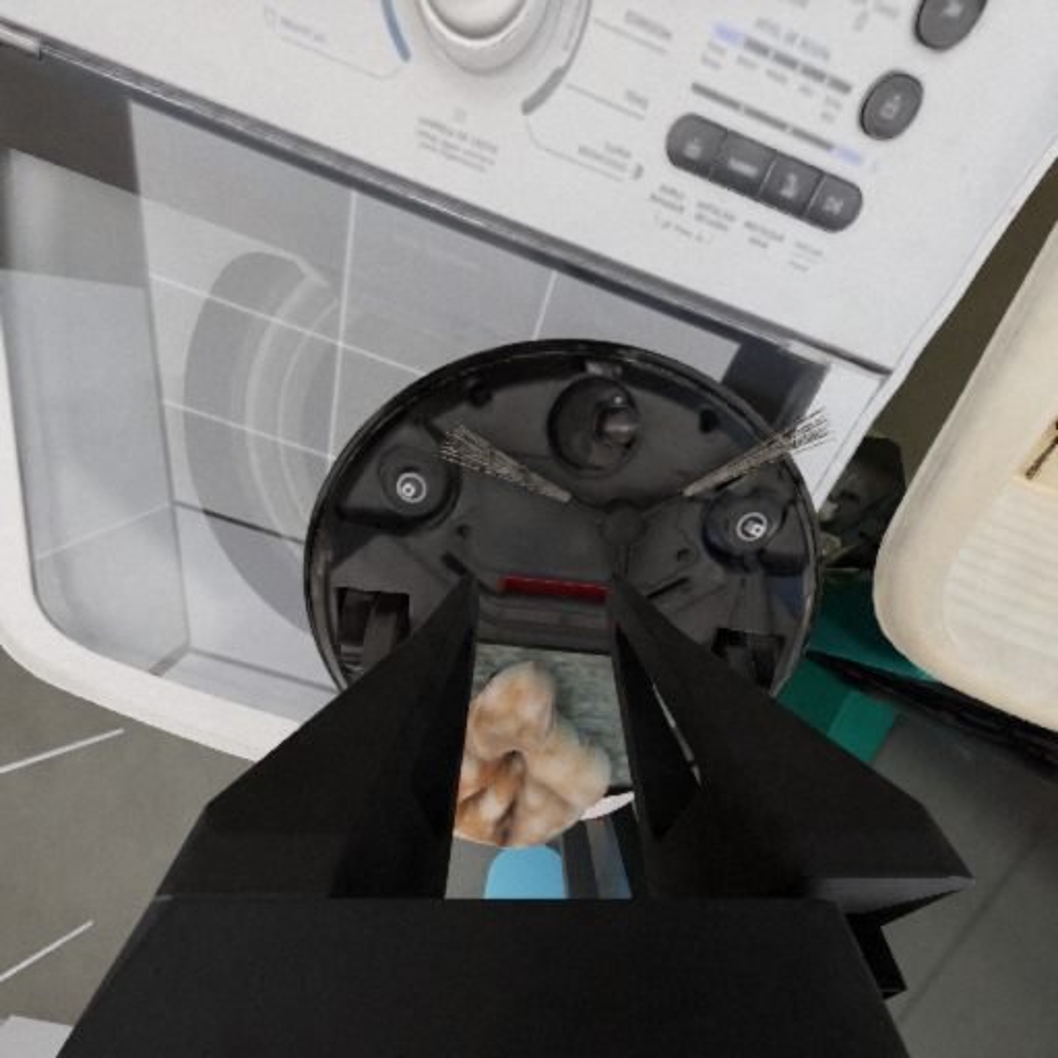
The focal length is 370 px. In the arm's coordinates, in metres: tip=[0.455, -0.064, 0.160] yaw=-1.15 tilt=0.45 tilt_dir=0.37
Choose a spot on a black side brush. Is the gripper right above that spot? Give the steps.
Black side brush: at (629, 532)
Going straight down, the gripper lands at: (533, 535)
Offset right in the picture ≈ 0.045 m
Offset up in the picture ≈ 0.004 m
Picture right, in the arm's axes = (cos(yaw), sin(yaw)) = (cos(-1.15), sin(-1.15)) = (0.408, -0.913)
Picture up, in the arm's axes = (-sin(yaw), cos(yaw)) = (0.913, 0.408)
Move = offset right × picture right + offset up × picture up = 0.045 × (0.408, -0.913) + 0.004 × (0.913, 0.408) = (0.022, -0.039) m
New position = tip + move = (0.455, -0.064) + (0.022, -0.039) = (0.477, -0.103) m
Length of the move = √(0.022² + (-0.039)²) = 0.045 m
Lined up (within 0.02 m)? 0.045 ≥ 0.02, so no
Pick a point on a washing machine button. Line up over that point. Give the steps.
Washing machine button: at (697, 153)
Going straight down, the gripper lands at: (533, 535)
Offset right in the picture ≈ 0.082 m
Offset up in the picture ≈ 0.189 m
Picture right, in the arm's axes = (cos(yaw), sin(yaw)) = (cos(-1.15), sin(-1.15)) = (0.408, -0.913)
Picture up, in the arm's axes = (-sin(yaw), cos(yaw)) = (0.913, 0.408)
Move = offset right × picture right + offset up × picture up = 0.082 × (0.408, -0.913) + 0.189 × (0.913, 0.408) = (0.206, 0.002) m
New position = tip + move = (0.455, -0.064) + (0.206, 0.002) = (0.661, -0.062) m
Length of the move = √(0.206² + 0.002²) = 0.206 m
Lined up before the move (within 0.02 m)? 0.206 ≥ 0.02, so no
